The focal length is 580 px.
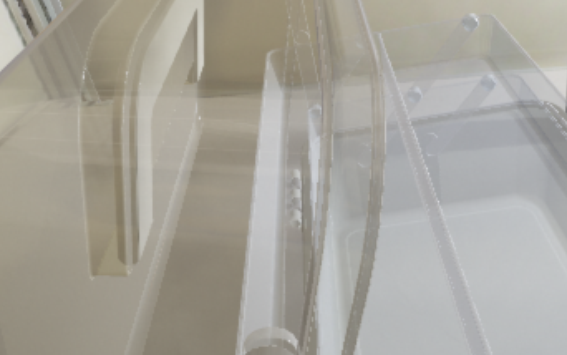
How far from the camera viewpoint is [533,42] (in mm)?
578

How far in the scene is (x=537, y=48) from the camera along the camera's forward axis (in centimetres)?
58.1

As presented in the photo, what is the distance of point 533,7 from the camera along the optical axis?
0.558 m

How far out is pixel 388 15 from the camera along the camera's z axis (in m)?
0.595

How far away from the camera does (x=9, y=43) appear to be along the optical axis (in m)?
0.649
